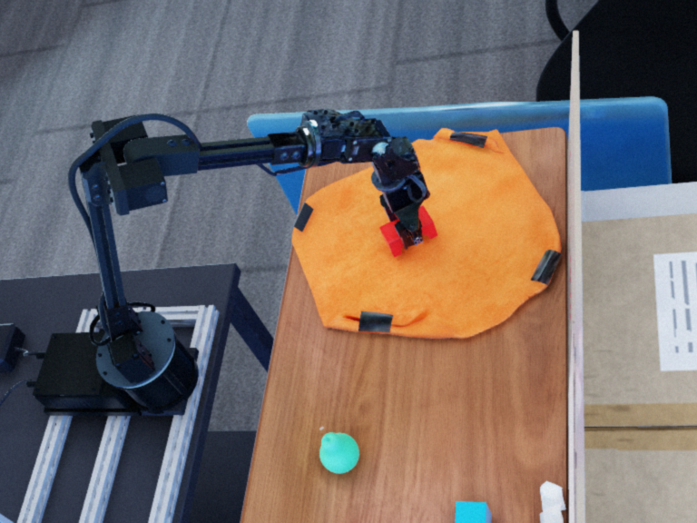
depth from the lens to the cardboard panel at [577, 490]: 81 cm.
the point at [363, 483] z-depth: 104 cm.
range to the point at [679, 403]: 97 cm.
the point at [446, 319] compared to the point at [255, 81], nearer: The point at [446, 319].
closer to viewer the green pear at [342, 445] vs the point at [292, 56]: The green pear at [342, 445].
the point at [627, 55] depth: 161 cm.
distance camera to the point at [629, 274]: 106 cm.
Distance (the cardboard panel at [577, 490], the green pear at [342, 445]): 29 cm.
